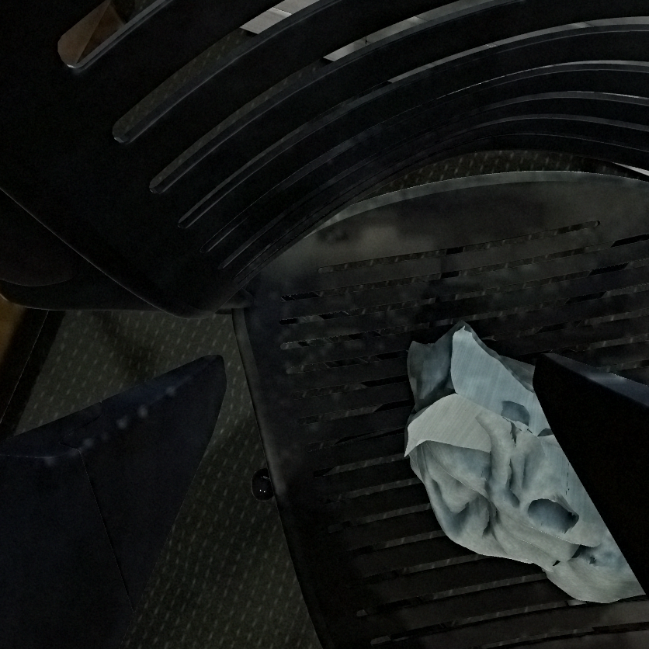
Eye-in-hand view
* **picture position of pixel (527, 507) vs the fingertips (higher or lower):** lower
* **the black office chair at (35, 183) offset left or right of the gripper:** left: 10.8 centimetres
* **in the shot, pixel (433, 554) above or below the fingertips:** below
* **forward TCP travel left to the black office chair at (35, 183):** 3.6 centimetres
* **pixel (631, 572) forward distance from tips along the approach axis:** 5.5 centimetres
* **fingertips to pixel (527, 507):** 18.1 centimetres
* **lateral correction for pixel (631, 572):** right
